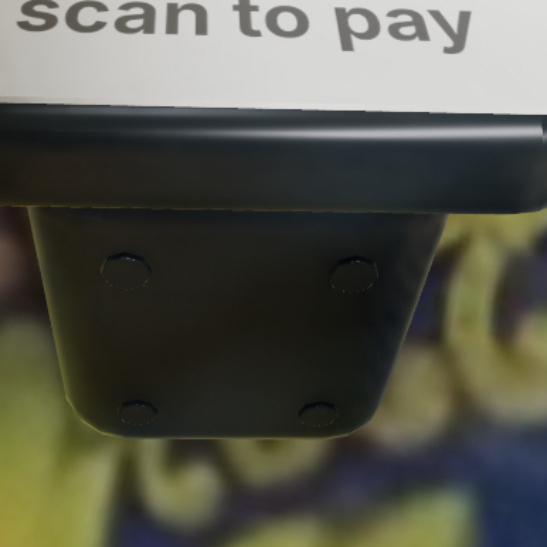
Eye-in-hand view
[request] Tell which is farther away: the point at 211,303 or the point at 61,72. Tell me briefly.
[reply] The point at 211,303 sits farther back.
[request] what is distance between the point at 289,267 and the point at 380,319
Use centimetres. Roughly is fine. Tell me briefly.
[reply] 2 cm or so.
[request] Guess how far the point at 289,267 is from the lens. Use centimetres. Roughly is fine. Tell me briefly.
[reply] Approximately 12 cm.
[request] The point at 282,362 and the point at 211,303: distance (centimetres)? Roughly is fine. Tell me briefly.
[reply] About 2 cm.
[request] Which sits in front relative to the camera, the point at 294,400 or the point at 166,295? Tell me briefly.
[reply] The point at 166,295, I think.
